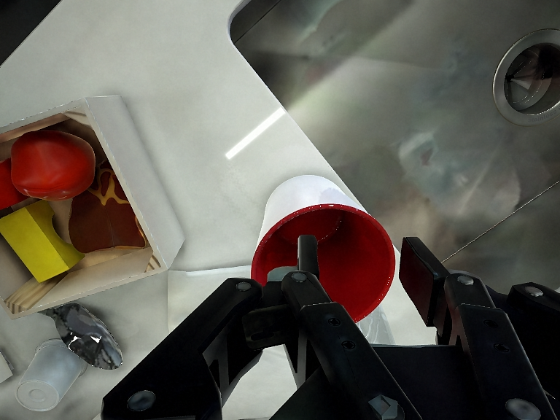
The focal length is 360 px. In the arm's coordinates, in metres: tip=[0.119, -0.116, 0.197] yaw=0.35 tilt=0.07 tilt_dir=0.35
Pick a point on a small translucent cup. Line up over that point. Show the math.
Small translucent cup: pixel (39, 394)
Spot straight below the gripper: (320, 189)
Gap right in the image: about -0.246 m
Gap up in the image: about -0.187 m
Image right, in the arm's axes = (cos(yaw), sin(yaw)) = (cos(0.35), sin(0.35)) = (0.939, 0.343)
Image up, in the arm's axes = (-sin(yaw), cos(yaw)) = (-0.343, 0.939)
Move = gap right * image right + gap up * image up = -0.246 * (0.939, 0.343) + (-0.187) * (-0.343, 0.939) = (-0.167, -0.260) m
New position = tip + move = (0.119, -0.116) + (-0.167, -0.260) = (-0.048, -0.376) m
Length of the move = sqrt((-0.167)^2 + (-0.260)^2) = 0.309 m
Lined up to begin with (within 0.02 m)? 0.309 >= 0.02, so no
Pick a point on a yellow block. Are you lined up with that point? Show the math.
Yellow block: pixel (30, 224)
Spot straight below the gripper: (320, 189)
Gap right in the image: about -0.227 m
Gap up in the image: about -0.029 m
Image right, in the arm's axes = (cos(yaw), sin(yaw)) = (cos(0.35), sin(0.35)) = (0.939, 0.343)
Image up, in the arm's axes = (-sin(yaw), cos(yaw)) = (-0.343, 0.939)
Move = gap right * image right + gap up * image up = -0.227 * (0.939, 0.343) + (-0.029) * (-0.343, 0.939) = (-0.203, -0.105) m
New position = tip + move = (0.119, -0.116) + (-0.203, -0.105) = (-0.084, -0.221) m
Length of the move = sqrt((-0.203)^2 + (-0.105)^2) = 0.229 m
Lined up (within 0.02 m)? 0.229 >= 0.02, so no
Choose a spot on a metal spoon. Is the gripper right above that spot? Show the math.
Metal spoon: pixel (90, 346)
Spot straight below the gripper: (320, 189)
Gap right in the image: about -0.215 m
Gap up in the image: about -0.167 m
Image right, in the arm's axes = (cos(yaw), sin(yaw)) = (cos(0.35), sin(0.35)) = (0.939, 0.343)
Image up, in the arm's axes = (-sin(yaw), cos(yaw)) = (-0.343, 0.939)
Move = gap right * image right + gap up * image up = -0.215 * (0.939, 0.343) + (-0.167) * (-0.343, 0.939) = (-0.145, -0.231) m
New position = tip + move = (0.119, -0.116) + (-0.145, -0.231) = (-0.026, -0.347) m
Length of the move = sqrt((-0.145)^2 + (-0.231)^2) = 0.273 m
Lined up (within 0.02 m)? 0.273 >= 0.02, so no
